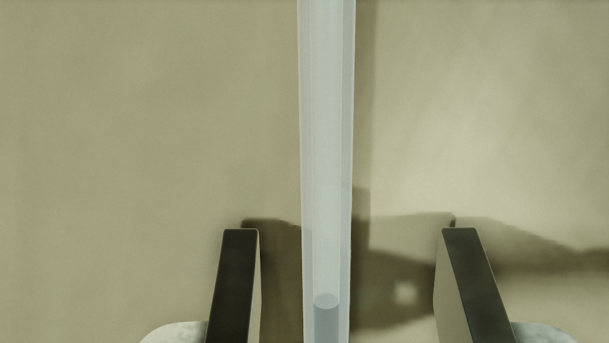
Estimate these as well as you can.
(1) Find the depth of the pen at pixel <325, 324>. Report lengths in millimetres. Tell me briefly.
Solution: 151 millimeters from the camera.
(2) The spot at <192, 225> to the pen at pixel <325, 324>, how far in millimetres? Tell me briefly.
Solution: That's roughly 35 millimeters.
(3) Estimate the distance that separates the spot at <586, 26> and the spot at <35, 208>. Report lengths in millimetres. Tell me briefly.
Solution: My estimate is 116 millimeters.
(4) What distance separates the spot at <294, 130> from the camera in millimetres? Tell me briefly.
Solution: 141 millimeters or so.
(5) Give the depth of the spot at <35, 208> relative to the camera. Report lengths in millimetres. Tell me briefly.
Solution: Maybe 149 millimeters.
(6) What distance separates the spot at <586, 26> from the camera in millimetres? Tell me briefly.
Solution: Around 132 millimeters.
(7) Measure how far the spot at <596, 74> and the spot at <140, 188> are from each other. Report lengths in millimetres. Tell me briefly.
Solution: roughly 94 millimeters
(8) Say how far the spot at <540, 164> is from the spot at <294, 130>. Report lengths in millimetres. Tell me briefly.
Solution: roughly 51 millimeters
